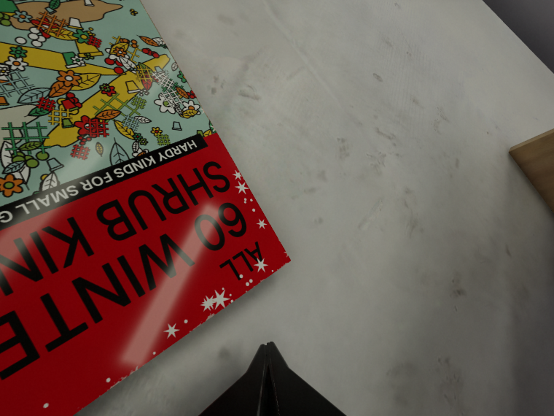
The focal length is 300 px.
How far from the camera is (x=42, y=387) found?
87 mm

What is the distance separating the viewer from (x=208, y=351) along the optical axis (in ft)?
0.44

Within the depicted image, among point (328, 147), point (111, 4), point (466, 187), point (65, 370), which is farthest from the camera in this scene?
point (466, 187)

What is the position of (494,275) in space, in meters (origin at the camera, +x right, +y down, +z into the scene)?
(0.184, 0.057, 0.266)

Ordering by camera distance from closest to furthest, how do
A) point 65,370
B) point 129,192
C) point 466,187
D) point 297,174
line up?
point 65,370 → point 129,192 → point 297,174 → point 466,187

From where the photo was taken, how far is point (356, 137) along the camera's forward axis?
0.23m

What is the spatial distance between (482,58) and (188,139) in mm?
458

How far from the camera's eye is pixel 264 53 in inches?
8.51

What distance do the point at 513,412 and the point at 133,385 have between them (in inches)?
10.13

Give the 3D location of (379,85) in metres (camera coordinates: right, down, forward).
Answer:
(0.091, -0.110, 0.276)

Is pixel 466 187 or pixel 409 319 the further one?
pixel 466 187

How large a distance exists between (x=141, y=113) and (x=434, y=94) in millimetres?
301

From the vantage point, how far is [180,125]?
13.9cm

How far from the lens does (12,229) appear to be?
0.10 metres

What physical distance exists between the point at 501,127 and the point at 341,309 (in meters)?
0.34

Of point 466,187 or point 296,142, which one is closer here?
point 296,142

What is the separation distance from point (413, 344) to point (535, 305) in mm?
168

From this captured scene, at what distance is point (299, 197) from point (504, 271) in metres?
0.21

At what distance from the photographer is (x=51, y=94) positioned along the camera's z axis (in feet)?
0.38

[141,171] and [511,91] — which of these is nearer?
[141,171]

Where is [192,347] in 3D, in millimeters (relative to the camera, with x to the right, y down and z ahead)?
(-37, 62, 132)

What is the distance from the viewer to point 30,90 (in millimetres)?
111

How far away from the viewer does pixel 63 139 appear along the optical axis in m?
0.11
